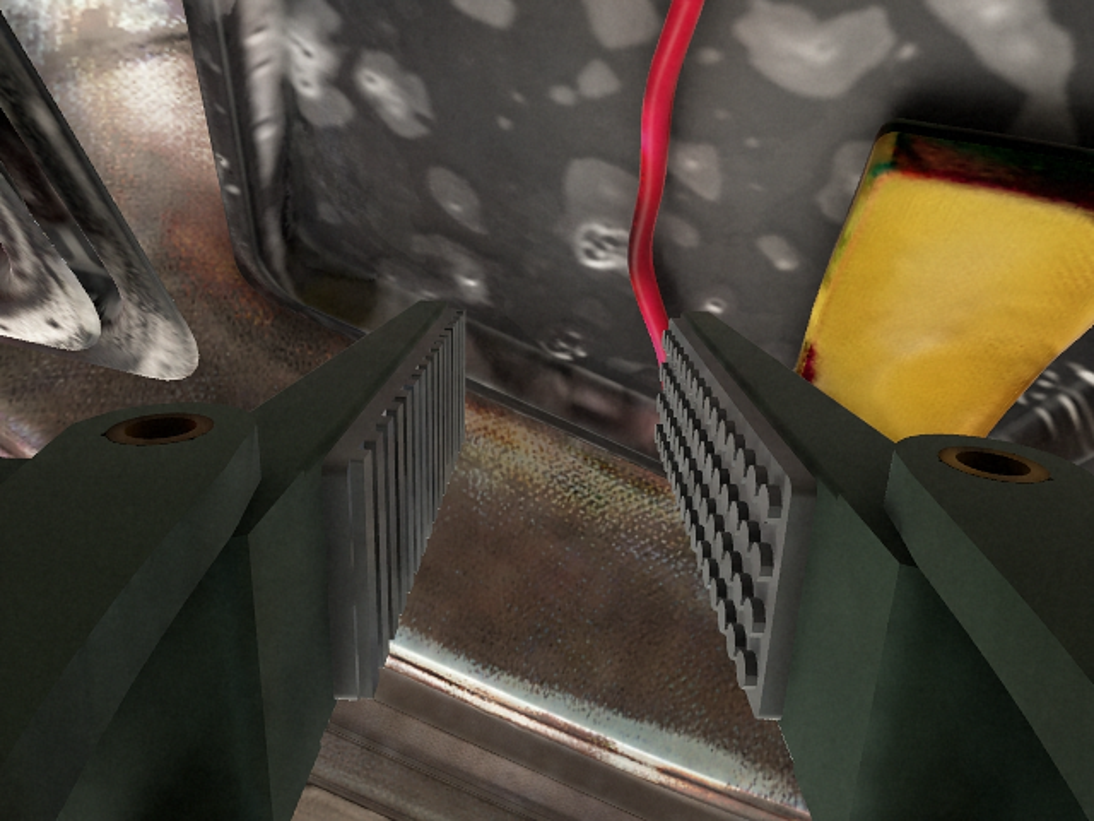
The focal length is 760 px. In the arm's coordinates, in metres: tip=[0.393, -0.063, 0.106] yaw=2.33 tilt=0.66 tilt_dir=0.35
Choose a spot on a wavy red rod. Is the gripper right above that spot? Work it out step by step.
Wavy red rod: pixel (640, 233)
Where the gripper would land: (694, 80)
Gap right in the image ~ -0.007 m
Gap up in the image ~ -0.040 m
Image right, in the arm's axes = (cos(yaw), sin(yaw)) = (cos(2.33), sin(2.33)) = (-0.688, 0.725)
Image up, in the arm's axes = (-sin(yaw), cos(yaw)) = (-0.725, -0.688)
Move = gap right * image right + gap up * image up = -0.007 * (-0.688, 0.725) + (-0.040) * (-0.725, -0.688) = (0.034, 0.022) m
Target = tip + move = (0.393, -0.063) + (0.034, 0.022) = (0.427, -0.041) m
Length of the move = sqrt(0.034**2 + 0.022**2) = 0.040 m
Lined up (within 0.02 m)? 0.040 >= 0.02, so no
